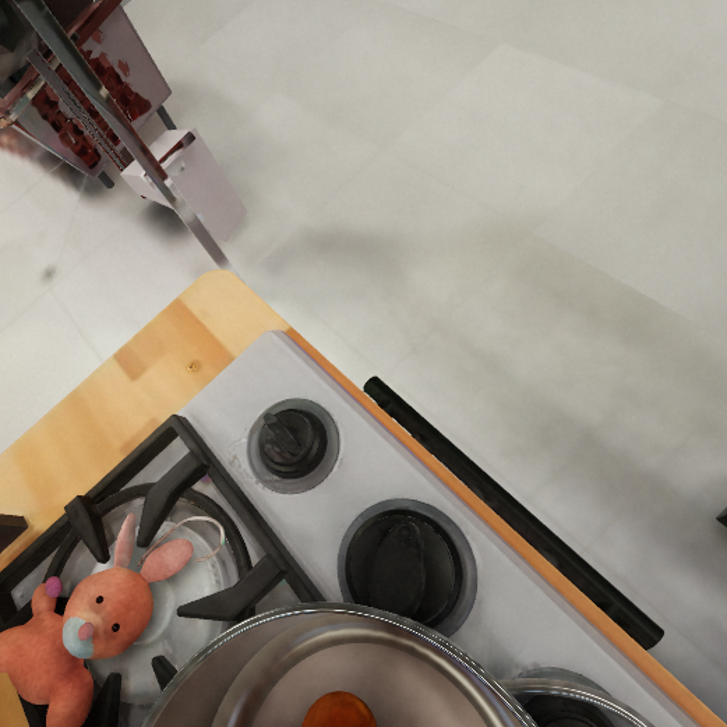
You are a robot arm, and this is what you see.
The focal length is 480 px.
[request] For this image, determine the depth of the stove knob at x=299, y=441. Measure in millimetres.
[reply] 231 mm
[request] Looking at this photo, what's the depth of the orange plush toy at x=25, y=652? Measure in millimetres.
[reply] 188 mm
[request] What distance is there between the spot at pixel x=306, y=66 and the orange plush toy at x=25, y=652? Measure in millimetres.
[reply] 1443 mm
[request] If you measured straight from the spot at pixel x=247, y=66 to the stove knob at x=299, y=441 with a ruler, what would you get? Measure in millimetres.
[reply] 1455 mm
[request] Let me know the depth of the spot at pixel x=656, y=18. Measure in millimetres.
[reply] 1126 mm
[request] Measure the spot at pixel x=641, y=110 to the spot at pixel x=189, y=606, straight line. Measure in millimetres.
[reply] 1208 mm
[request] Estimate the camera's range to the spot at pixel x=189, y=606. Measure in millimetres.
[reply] 205 mm
